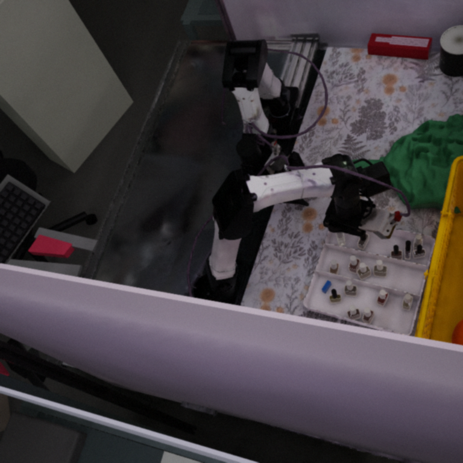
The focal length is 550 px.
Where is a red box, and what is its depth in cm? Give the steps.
Pixel: (395, 46)
Edge pixels: (367, 44), (430, 48)
Size in the image = √((430 − 367)² + (48 − 44)²) = 63 px
Physical size ≈ 18.8 cm
Distance = focal length × physical size / size in the image = 550 × 18.8 / 63 = 164.1 cm
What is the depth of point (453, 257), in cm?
135.9
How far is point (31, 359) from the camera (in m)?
1.160
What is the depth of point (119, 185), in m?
1.771
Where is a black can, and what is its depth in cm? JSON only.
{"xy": [448, 60], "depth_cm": 156.3}
